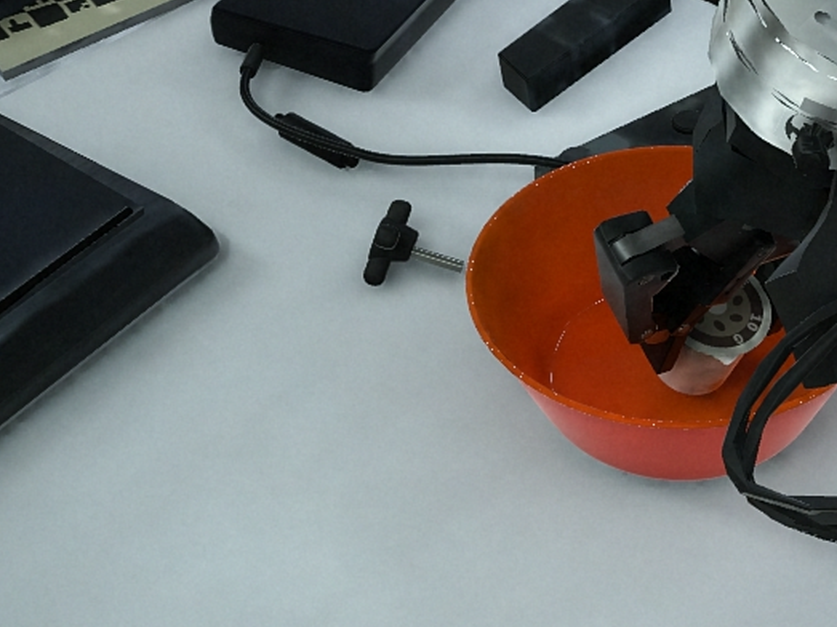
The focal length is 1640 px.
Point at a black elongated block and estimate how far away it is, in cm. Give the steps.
Position in the image: (524, 66)
Endpoints: (563, 3), (605, 60)
Apparent span = √((605 − 563)² + (60 − 3)²) = 71 px
True span ≈ 4.2 cm
Distance = focal length × true span ÷ apparent span = 1640 × 4.2 ÷ 71 = 97.0 cm
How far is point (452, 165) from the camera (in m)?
0.868
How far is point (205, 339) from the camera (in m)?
0.771
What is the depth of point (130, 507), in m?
0.690
